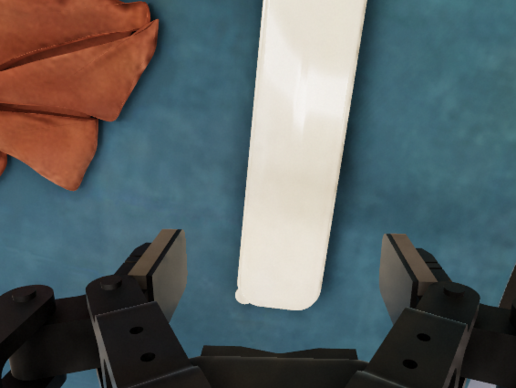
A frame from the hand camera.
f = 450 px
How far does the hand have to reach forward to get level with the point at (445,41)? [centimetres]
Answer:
11.7
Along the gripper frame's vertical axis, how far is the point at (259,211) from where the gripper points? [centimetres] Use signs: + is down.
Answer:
1.7
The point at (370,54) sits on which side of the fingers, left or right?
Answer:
right
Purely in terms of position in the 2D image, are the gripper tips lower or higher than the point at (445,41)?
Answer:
Lower.
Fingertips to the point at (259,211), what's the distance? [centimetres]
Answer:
10.0
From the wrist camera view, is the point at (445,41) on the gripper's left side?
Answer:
Nope.
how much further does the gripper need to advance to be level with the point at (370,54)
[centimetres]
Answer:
11.8
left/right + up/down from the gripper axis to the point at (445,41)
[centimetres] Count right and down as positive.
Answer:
[8.6, -7.4]
